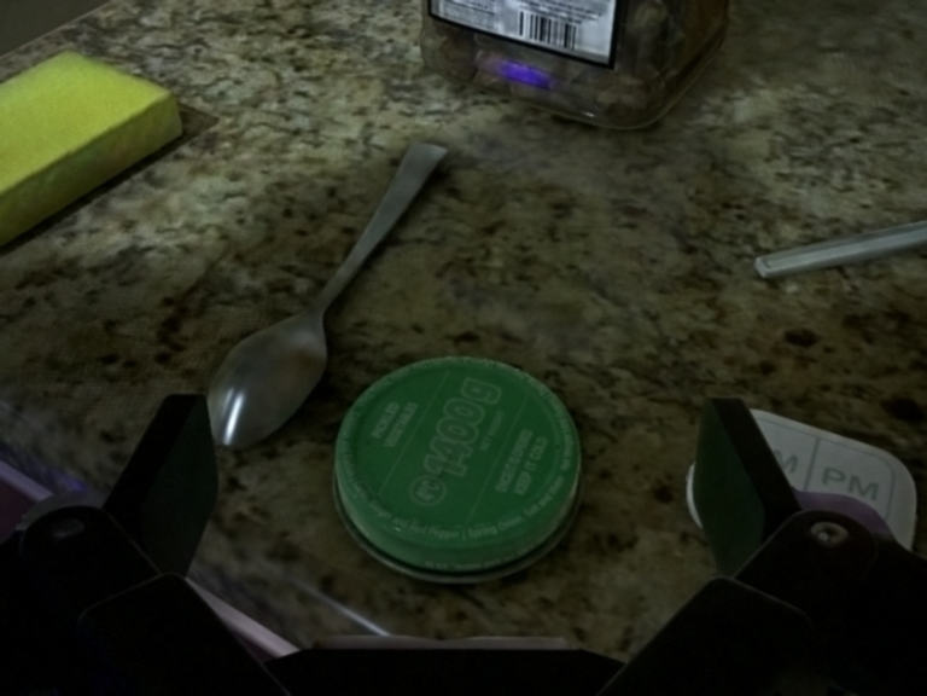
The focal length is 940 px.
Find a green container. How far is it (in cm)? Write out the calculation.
Position in the image: (477, 429)
Endpoints: (333, 470), (581, 470)
Apparent size = 581 - 333 = 248 px
True size: about 7.0 cm
Depth = focal length * true size / apparent size = 940 * 7.0 / 248 = 26.5 cm
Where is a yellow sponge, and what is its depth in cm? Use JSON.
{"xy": [93, 120], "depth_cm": 38.5}
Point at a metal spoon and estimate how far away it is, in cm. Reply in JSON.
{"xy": [242, 392], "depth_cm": 29.3}
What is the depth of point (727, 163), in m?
0.401
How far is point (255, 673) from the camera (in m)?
0.094
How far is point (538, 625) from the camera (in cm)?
25.0
